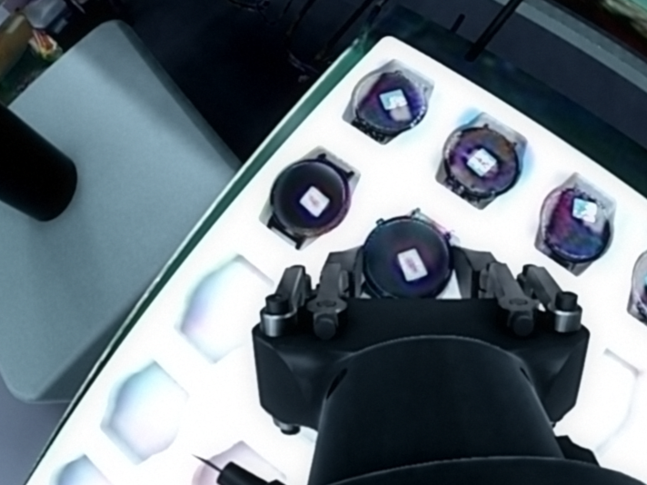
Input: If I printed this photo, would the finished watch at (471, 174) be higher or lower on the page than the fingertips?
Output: higher
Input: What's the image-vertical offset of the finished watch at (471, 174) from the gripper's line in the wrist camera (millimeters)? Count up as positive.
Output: 35
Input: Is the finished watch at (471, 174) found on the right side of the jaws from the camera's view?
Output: yep
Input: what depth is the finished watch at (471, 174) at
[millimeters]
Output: 261
